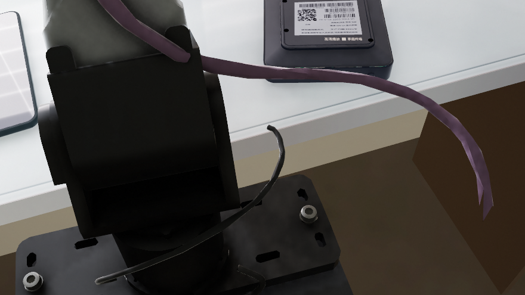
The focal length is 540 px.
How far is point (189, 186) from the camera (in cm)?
28.0
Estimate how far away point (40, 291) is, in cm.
32.6
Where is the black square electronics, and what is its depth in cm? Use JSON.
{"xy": [322, 33], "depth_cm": 46.5}
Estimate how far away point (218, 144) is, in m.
0.262
